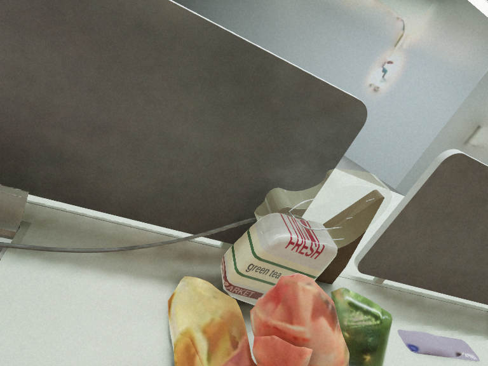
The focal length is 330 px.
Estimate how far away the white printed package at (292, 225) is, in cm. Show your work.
Physical size ≈ 13.9 cm
Endpoints: (265, 197), (329, 263)
Apparent size = √((329 − 265)² + (263 − 197)²) = 92 px
Depth = focal length × physical size / apparent size = 330 × 13.9 / 92 = 49.9 cm
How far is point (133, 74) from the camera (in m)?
0.418
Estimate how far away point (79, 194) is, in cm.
49.2
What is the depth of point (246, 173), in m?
0.530
